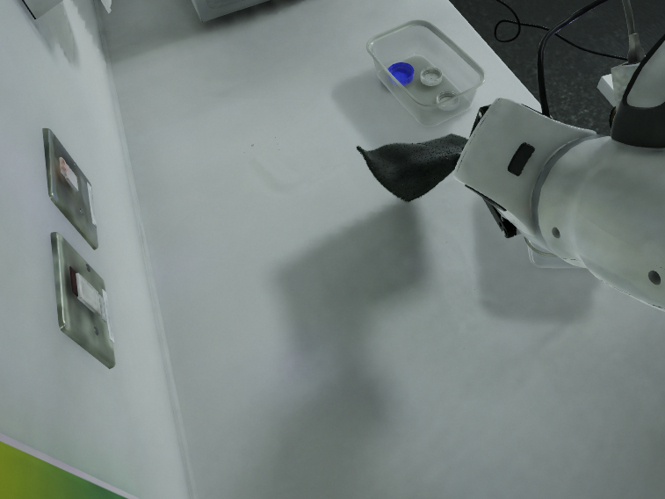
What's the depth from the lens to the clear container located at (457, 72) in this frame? Approx. 81 cm
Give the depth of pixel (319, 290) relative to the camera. Approx. 67 cm
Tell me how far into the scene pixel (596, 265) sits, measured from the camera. Approx. 32 cm
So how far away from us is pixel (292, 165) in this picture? Approx. 78 cm
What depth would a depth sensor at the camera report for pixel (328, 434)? Approx. 58 cm
